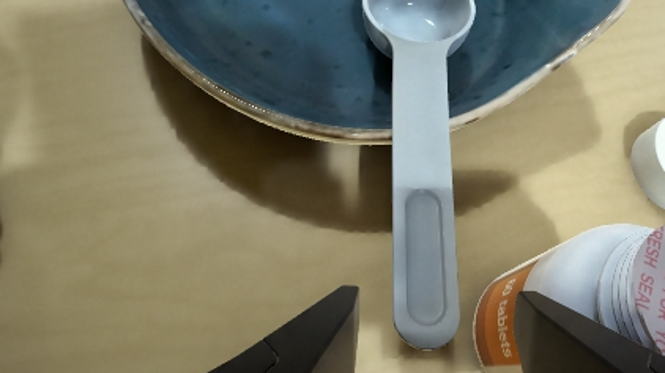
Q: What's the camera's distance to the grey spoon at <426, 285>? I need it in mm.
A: Roughly 130 millimeters.
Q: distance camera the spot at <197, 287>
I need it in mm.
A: Roughly 172 millimeters.
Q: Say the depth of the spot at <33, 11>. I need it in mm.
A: Roughly 211 millimeters.
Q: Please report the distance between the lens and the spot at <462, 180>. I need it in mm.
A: Roughly 190 millimeters.
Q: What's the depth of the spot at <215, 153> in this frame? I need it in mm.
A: Roughly 191 millimeters.
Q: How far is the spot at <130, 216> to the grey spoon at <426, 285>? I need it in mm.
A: Roughly 111 millimeters.
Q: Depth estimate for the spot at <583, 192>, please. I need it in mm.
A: Roughly 190 millimeters.
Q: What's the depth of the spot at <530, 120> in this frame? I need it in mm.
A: Roughly 202 millimeters.
